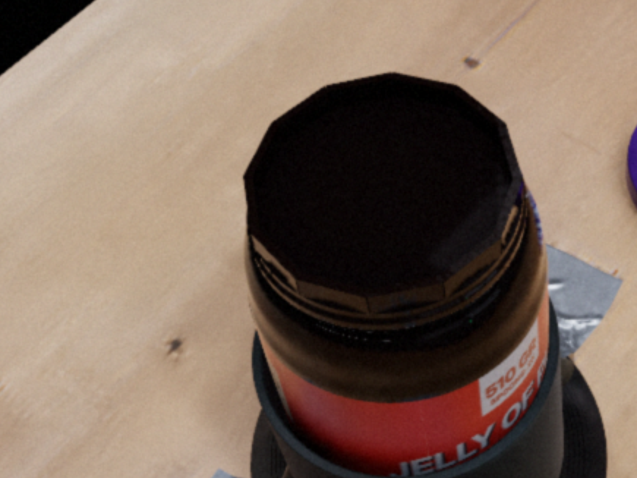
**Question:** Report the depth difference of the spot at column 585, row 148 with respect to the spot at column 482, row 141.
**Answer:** The depth of the spot at column 585, row 148 exceeds that of the spot at column 482, row 141 by 15.4 cm.

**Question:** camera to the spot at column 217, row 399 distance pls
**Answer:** Looking through the camera, the spot at column 217, row 399 is about 38.4 cm away.

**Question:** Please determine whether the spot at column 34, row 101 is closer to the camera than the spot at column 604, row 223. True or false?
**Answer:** False

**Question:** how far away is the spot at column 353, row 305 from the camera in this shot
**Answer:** The distance from the camera to the spot at column 353, row 305 comes out to 24.4 cm.

